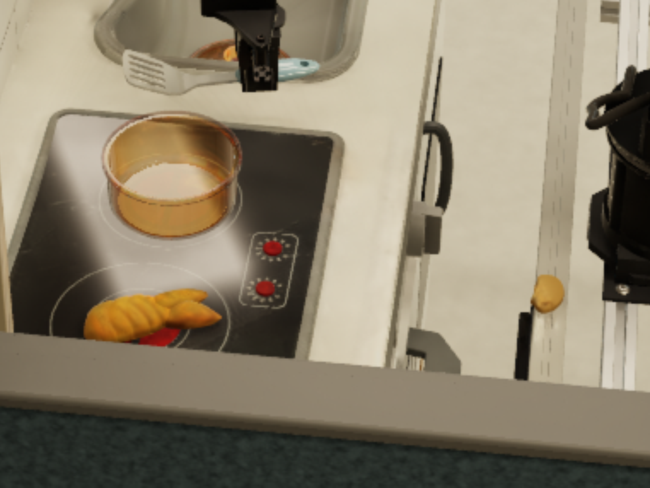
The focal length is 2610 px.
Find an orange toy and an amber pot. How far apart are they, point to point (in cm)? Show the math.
Orange toy: at (188, 311), depth ≈ 157.2 cm
Amber pot: at (178, 171), depth ≈ 168.2 cm
Difference in the image plane ≈ 8.5 cm
Depth difference = 168.2 - 157.2 = 11.0 cm
Straight-line distance = sqrt(difference in the image plane^2 + depth difference^2) = sqrt(8.5^2 + 11.0^2) = 13.9 cm
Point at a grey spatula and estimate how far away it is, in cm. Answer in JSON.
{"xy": [171, 77], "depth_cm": 165.0}
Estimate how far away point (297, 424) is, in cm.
124.0
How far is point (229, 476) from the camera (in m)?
1.27
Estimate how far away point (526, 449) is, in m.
1.24
